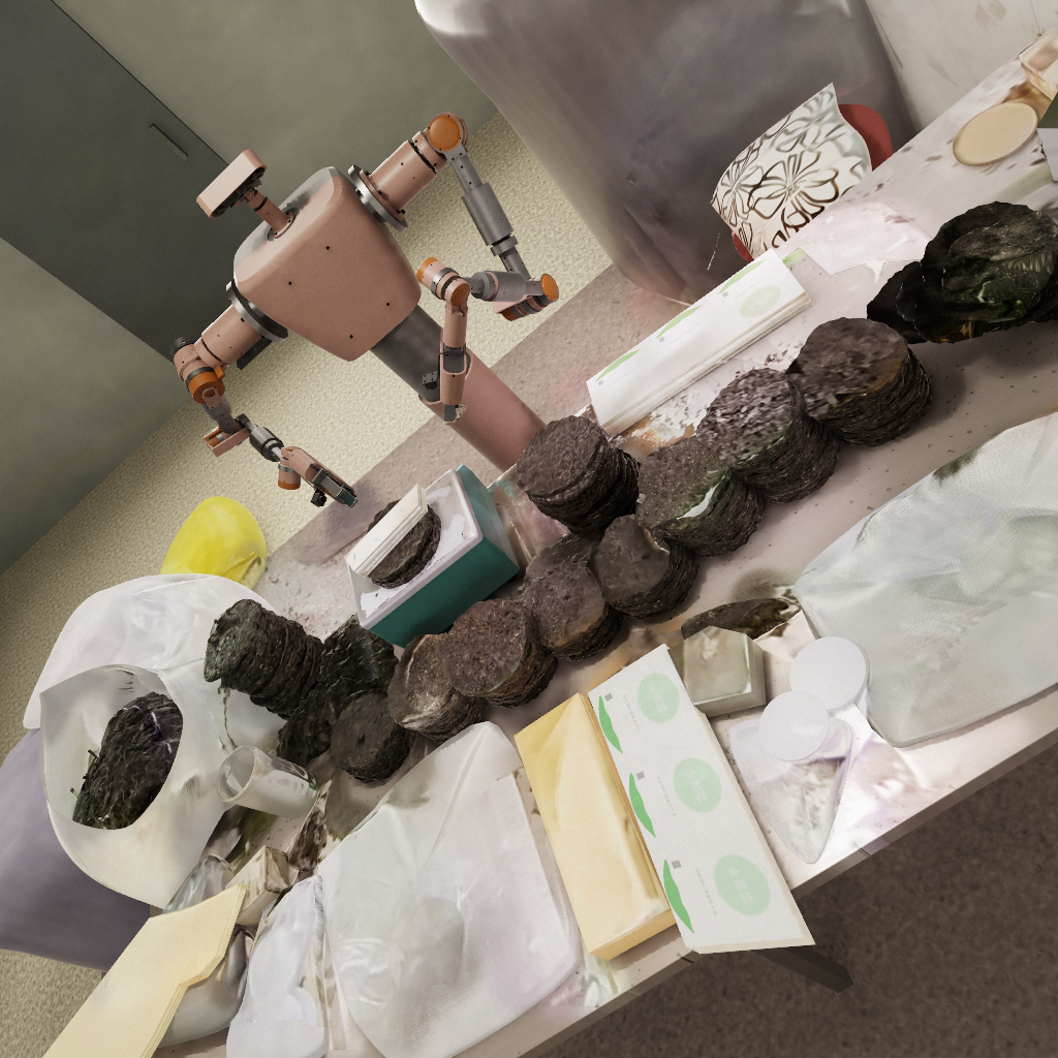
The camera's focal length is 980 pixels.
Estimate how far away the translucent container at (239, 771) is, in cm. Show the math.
Actual size ≈ 21.3 cm
Edges: (220, 769), (315, 793)
Size in pixels = √((315 − 220)² + (793 − 769)²) = 98 px
Depth = focal length × actual size ÷ size in pixels = 980 × 21.3 ÷ 98 = 213.0 cm
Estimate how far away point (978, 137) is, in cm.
195.6
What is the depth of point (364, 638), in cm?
229.2
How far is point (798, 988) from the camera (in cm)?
200.5
